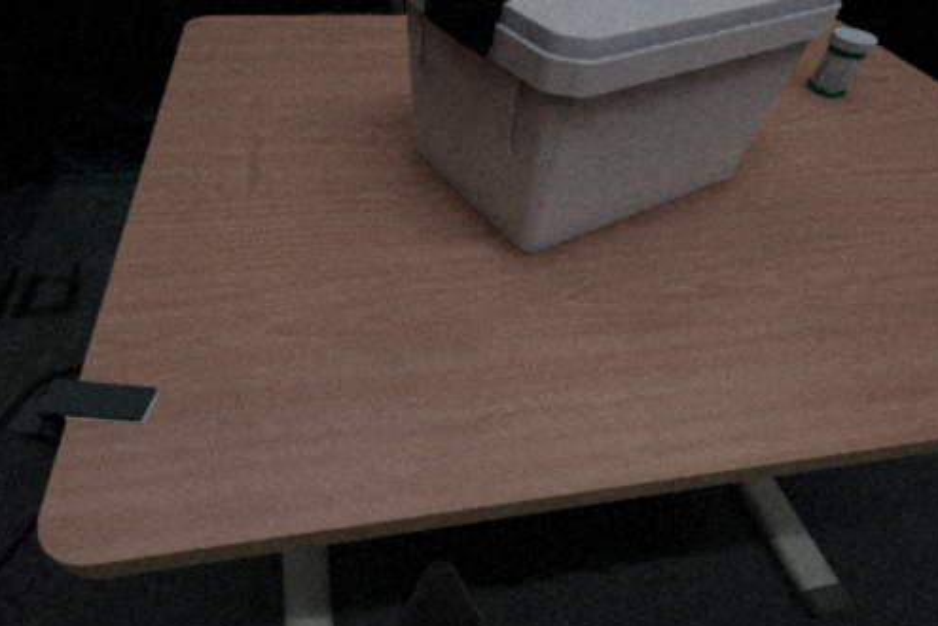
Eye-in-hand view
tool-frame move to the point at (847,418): right 0.22 meters, then down 0.06 meters, then forward 0.19 meters
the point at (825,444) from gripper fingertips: 0.27 meters
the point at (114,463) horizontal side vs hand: left
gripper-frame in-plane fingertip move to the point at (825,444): right 0.20 meters, then down 0.07 meters
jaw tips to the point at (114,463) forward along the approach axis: 0.15 meters
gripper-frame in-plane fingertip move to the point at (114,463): left 0.15 meters, then down 0.06 meters
